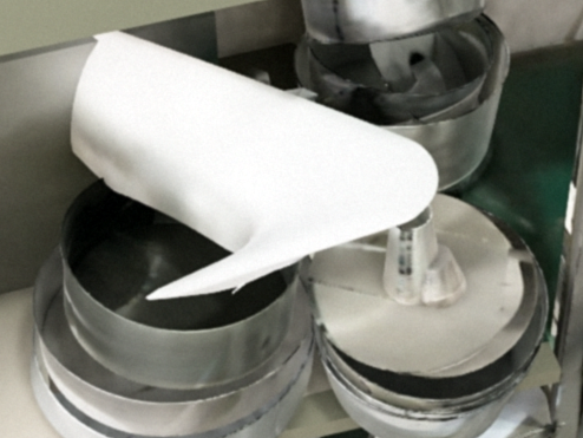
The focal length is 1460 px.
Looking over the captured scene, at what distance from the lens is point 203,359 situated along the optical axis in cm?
129.0

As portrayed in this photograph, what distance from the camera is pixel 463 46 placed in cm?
154.9

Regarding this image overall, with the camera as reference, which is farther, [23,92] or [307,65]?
[307,65]

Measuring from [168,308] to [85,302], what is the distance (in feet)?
0.381

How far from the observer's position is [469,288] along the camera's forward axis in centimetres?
135.9

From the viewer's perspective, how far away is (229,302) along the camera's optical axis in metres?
1.402

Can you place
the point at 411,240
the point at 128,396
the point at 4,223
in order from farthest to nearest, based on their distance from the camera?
the point at 4,223, the point at 128,396, the point at 411,240

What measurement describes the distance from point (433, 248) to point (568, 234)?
0.452 feet

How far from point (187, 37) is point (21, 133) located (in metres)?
0.185

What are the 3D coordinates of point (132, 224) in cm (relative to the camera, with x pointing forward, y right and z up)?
(146.2, -15.9, -0.6)

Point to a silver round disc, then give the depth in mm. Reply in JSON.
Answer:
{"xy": [427, 293], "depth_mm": 1340}

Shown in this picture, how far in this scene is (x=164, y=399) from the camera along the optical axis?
54.59 inches

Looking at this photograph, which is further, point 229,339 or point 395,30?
point 395,30

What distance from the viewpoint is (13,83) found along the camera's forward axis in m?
1.342

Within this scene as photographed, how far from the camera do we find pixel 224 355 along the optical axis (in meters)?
1.298

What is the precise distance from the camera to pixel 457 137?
56.52 inches

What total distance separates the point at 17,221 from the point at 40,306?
102mm

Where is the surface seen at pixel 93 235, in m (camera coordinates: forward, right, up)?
(1.426, -0.192, -0.016)
